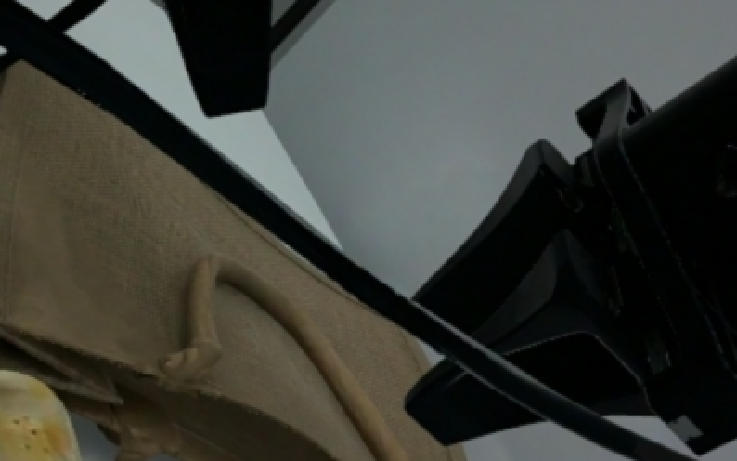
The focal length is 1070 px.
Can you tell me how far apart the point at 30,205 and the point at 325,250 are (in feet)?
1.203

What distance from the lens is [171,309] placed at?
521 mm

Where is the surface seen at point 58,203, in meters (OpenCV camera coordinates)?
(-0.155, -0.014, 0.520)

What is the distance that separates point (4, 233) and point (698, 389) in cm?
32.5

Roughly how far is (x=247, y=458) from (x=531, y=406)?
36.6 cm

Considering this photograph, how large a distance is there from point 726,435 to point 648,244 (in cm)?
4.9

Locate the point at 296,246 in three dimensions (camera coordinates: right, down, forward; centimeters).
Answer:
(-1.1, 0.2, 16.5)

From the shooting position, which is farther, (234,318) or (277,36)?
(277,36)

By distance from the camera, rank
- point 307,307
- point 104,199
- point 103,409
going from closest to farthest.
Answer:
1. point 103,409
2. point 104,199
3. point 307,307

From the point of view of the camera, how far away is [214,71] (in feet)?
1.117

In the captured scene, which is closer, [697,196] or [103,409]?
[697,196]

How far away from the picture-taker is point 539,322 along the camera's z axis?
11.01 inches

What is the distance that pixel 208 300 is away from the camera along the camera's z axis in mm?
516

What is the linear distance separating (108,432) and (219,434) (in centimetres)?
7.5

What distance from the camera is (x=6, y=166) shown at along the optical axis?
510 mm

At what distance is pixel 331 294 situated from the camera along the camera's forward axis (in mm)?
758

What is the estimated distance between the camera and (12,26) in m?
0.108

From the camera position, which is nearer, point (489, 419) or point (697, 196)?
point (697, 196)

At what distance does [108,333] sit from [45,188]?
0.335 ft

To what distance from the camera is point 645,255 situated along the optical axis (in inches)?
10.61

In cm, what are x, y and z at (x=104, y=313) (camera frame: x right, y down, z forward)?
(-11.9, 3.7, 47.3)

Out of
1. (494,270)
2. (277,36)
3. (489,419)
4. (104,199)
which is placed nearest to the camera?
(489,419)

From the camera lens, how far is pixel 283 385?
0.536m
